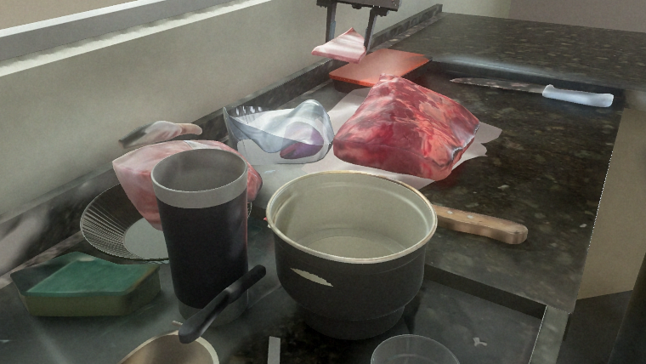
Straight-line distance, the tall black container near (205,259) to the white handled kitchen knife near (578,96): 92 cm.
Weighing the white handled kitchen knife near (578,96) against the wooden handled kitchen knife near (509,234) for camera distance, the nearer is the wooden handled kitchen knife.
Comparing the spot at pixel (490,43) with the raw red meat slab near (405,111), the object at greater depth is the spot at pixel (490,43).
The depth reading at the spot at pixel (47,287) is 60 cm.
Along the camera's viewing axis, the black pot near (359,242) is 67 cm out.
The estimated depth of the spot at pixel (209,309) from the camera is 50 cm.
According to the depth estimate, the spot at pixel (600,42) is 153 cm from the camera.
